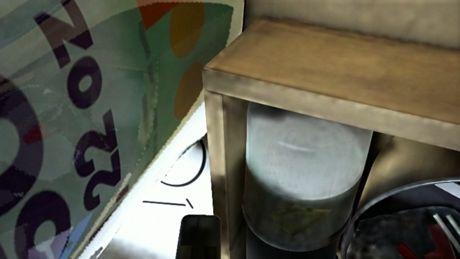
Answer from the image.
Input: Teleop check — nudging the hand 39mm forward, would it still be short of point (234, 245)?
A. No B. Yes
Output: A. No
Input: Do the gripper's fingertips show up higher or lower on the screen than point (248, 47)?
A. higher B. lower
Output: B. lower
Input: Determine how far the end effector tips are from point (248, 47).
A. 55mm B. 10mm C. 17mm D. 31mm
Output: A. 55mm
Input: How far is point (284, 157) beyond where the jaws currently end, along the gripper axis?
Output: 9mm
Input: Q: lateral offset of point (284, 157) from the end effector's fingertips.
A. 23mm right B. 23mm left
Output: A. 23mm right
